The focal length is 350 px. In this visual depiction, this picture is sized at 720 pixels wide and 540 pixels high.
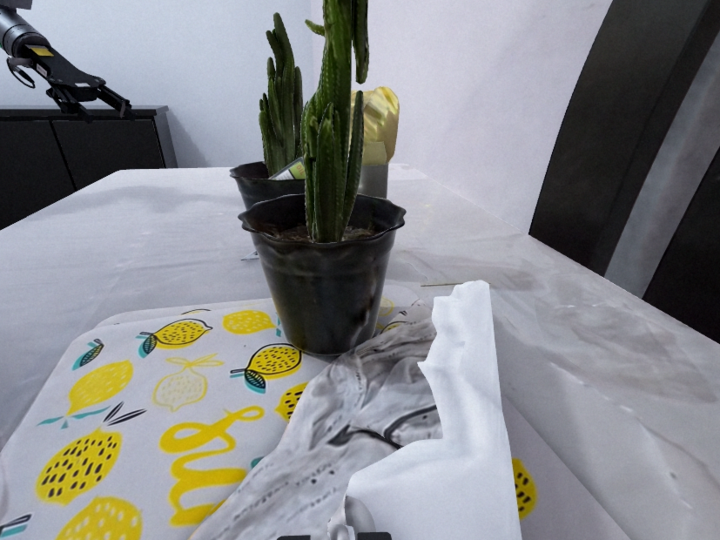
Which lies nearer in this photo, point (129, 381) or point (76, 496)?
point (76, 496)

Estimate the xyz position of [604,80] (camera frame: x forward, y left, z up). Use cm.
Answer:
(46.6, -31.0, 23.8)

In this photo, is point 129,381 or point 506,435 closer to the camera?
point 506,435

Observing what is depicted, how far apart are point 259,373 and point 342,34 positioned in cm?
22.2

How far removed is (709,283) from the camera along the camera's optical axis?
1.232ft

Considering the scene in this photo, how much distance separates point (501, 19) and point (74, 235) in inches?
34.34

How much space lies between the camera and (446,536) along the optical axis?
9.2cm

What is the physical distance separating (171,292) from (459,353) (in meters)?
0.309

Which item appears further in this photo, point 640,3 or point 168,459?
point 640,3

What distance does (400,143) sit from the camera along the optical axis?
1.274m

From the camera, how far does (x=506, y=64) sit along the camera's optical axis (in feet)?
2.489

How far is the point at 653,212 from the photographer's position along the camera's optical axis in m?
0.517

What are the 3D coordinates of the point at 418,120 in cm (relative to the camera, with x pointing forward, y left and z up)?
(113.3, -18.1, 46.1)

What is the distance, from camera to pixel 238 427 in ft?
0.685

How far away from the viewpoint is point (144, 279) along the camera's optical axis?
1.262 feet

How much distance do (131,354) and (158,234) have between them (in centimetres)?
28.6

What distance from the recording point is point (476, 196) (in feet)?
2.944
